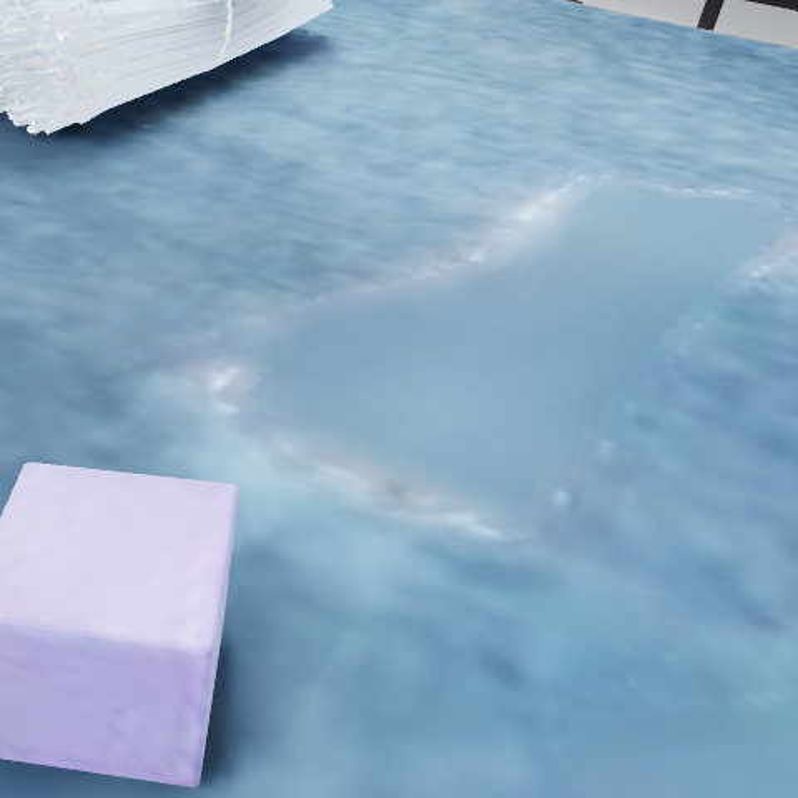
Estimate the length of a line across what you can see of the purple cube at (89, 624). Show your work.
Real size ≈ 4.8 cm
Opposite edges: (69, 767), (112, 470)
Size in the image = √((112 - 69)² + (767 - 470)²) = 300 px
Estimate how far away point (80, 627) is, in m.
0.135
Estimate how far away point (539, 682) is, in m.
0.179
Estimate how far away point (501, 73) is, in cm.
52.7
